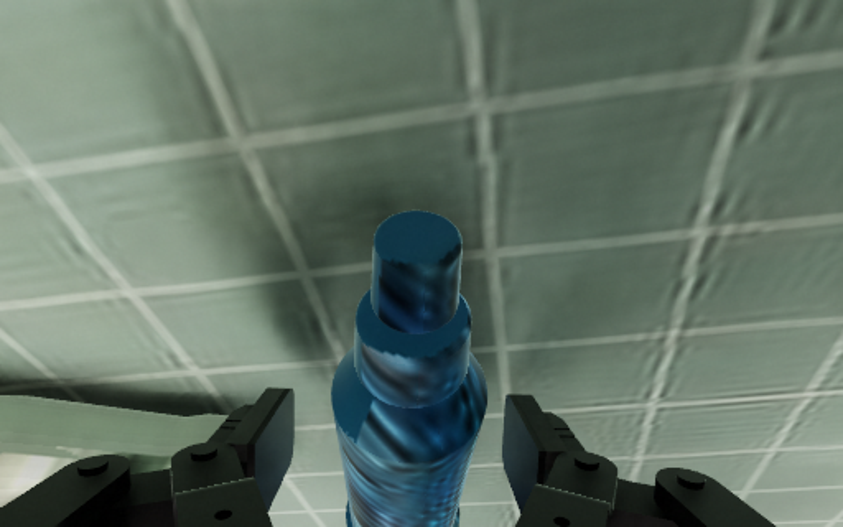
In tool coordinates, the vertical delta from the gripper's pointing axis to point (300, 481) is 57 mm down.
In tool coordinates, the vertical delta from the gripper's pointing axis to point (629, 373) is 10 mm up.
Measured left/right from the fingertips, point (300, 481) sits 44 mm left.
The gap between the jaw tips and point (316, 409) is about 46 mm.
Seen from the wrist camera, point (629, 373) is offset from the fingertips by 72 mm right.
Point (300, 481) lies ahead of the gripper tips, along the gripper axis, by 72 mm.
